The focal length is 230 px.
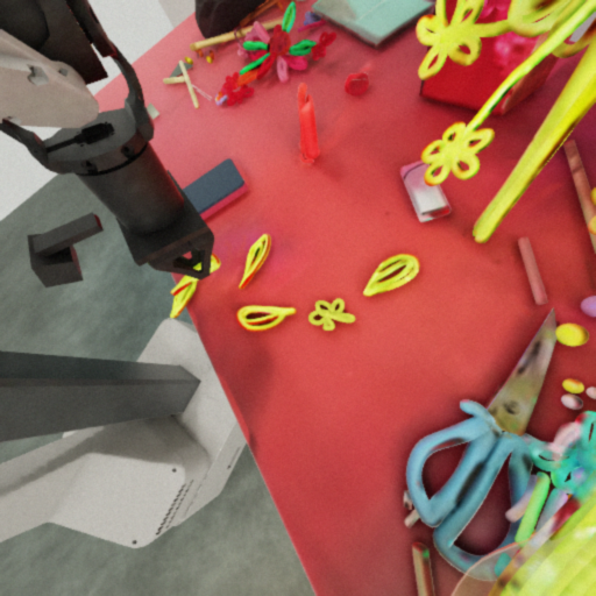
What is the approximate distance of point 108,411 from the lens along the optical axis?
1.802 feet

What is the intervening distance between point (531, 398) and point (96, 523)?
2.974 ft

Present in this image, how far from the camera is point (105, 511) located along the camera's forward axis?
56.7cm

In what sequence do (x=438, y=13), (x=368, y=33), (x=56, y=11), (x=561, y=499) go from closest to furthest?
(x=56, y=11) → (x=561, y=499) → (x=438, y=13) → (x=368, y=33)

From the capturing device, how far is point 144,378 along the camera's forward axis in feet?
2.024

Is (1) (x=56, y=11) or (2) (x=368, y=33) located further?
(2) (x=368, y=33)

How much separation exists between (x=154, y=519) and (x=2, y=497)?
307 mm

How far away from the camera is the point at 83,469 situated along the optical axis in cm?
56.3

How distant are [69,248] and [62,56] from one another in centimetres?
13.6

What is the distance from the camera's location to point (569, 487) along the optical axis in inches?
6.24

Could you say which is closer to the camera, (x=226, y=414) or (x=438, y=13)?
(x=438, y=13)

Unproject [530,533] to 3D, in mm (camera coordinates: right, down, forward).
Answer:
(152, 154, 151)

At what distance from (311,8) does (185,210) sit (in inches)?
24.04

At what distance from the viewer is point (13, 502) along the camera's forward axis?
1.522ft

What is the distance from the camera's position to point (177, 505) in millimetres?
625

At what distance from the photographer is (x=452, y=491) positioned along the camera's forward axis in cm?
17.6

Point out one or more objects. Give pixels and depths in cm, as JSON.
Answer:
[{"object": "dark rectangular block", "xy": [218, 186], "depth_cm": 36.6}, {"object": "blue handled scissors", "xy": [491, 441], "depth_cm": 18.0}, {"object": "thin wooden stick", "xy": [572, 147], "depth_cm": 24.0}, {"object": "teal flower", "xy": [584, 451], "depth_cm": 16.1}]

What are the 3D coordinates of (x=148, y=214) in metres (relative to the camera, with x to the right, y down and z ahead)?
(-0.123, -0.068, 0.189)
